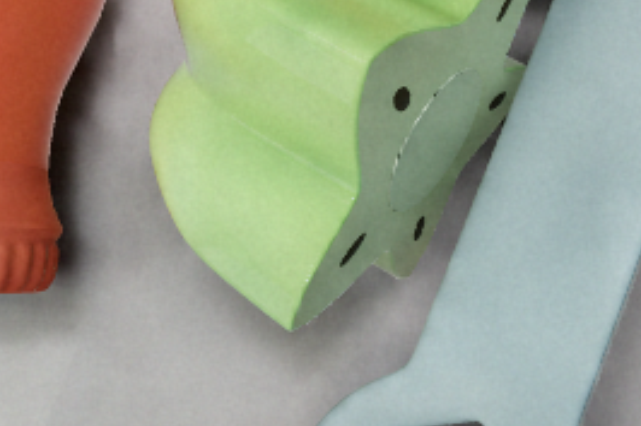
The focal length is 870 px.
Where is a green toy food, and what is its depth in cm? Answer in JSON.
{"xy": [379, 39], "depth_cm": 6.9}
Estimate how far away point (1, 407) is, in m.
0.111
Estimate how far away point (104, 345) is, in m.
0.112
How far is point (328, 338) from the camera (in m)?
0.111
